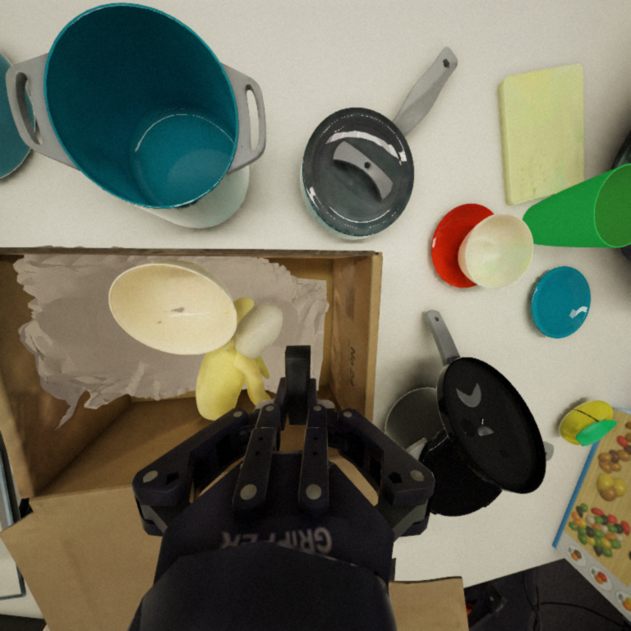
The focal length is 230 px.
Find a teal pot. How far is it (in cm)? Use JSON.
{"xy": [101, 107], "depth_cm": 17.4}
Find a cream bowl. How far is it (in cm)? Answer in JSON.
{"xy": [172, 282], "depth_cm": 18.7}
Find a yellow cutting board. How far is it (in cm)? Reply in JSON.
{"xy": [526, 135], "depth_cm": 27.2}
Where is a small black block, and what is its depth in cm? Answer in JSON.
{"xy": [300, 379], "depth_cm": 16.8}
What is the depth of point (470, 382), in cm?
25.3
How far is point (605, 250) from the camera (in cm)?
33.2
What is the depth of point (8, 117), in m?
0.181
